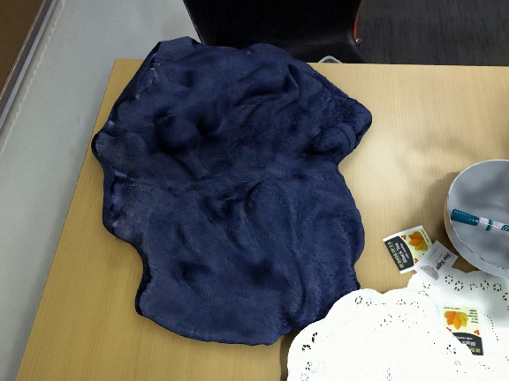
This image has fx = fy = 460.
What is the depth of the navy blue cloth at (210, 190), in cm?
68.4
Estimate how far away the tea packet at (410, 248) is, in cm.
64.9
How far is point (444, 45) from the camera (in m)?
1.853
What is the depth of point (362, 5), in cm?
198.4
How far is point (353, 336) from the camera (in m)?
0.582
